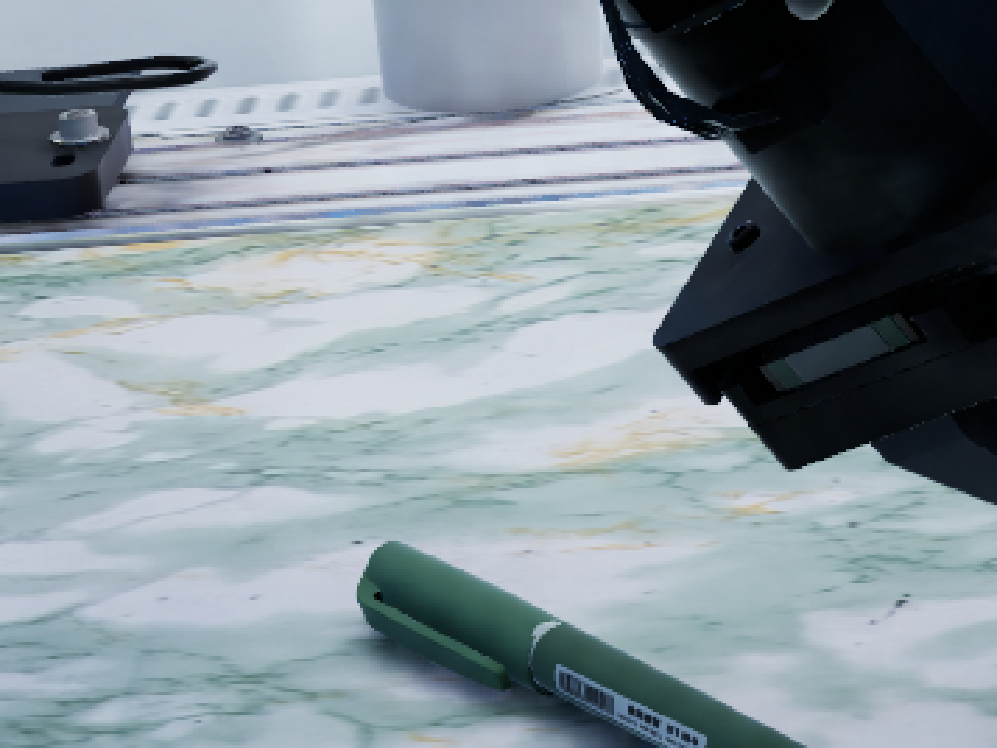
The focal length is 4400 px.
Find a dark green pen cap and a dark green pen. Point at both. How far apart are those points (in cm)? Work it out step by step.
Dark green pen cap: pixel (445, 595), depth: about 77.0 cm
Dark green pen: pixel (565, 665), depth: about 73.8 cm
Difference in the image plane: about 2.1 cm
Depth difference = 77.0 - 73.8 = 3.2 cm
Total distance = sqrt(difference in the image plane^2 + depth difference^2) = sqrt(2.1^2 + 3.2^2) = 3.8 cm
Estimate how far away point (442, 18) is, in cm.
113.7
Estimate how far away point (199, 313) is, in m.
1.00
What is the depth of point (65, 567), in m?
0.84
